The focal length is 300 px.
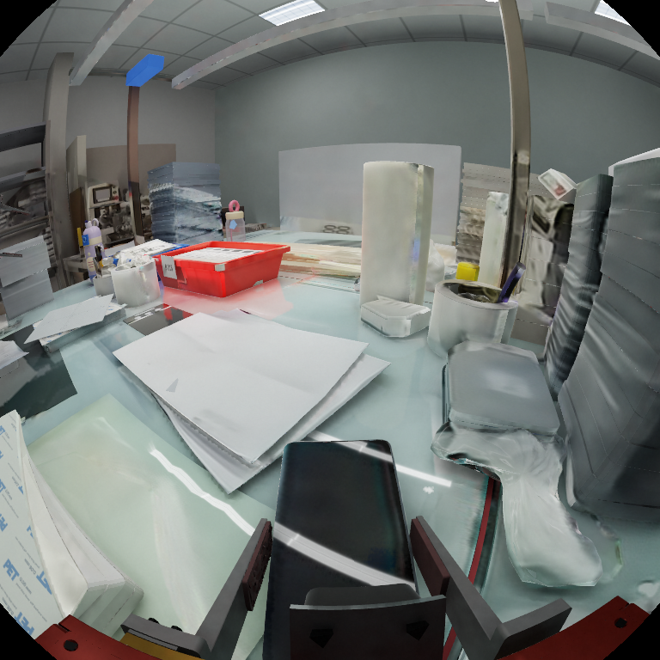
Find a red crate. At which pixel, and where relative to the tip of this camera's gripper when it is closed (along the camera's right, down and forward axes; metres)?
(202, 280), offset (-0.269, -0.214, 0.430)

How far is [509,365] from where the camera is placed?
277 mm

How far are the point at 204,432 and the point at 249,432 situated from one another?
45 mm

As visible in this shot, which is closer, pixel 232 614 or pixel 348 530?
pixel 232 614

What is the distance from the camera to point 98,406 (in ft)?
0.842

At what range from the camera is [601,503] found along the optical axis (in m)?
0.130

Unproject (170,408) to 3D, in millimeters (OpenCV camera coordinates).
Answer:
(-161, 79, 261)

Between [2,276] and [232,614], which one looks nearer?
[232,614]

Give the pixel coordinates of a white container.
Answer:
[126, 284]

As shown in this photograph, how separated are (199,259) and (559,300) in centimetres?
67.5

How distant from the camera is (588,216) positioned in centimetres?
20.9

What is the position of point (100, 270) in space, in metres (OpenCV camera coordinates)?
(-0.586, -0.153, 0.586)

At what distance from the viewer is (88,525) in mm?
133

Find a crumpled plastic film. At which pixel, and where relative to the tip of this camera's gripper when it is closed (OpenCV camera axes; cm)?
(543, 516), offset (13.6, 1.2, -0.2)

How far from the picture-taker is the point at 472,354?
0.988 feet

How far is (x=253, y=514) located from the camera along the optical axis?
17.3 centimetres

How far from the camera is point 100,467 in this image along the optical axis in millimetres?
186

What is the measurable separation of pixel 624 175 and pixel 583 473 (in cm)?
23.7

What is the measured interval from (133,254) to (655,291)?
0.964m

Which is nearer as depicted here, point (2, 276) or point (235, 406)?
point (235, 406)
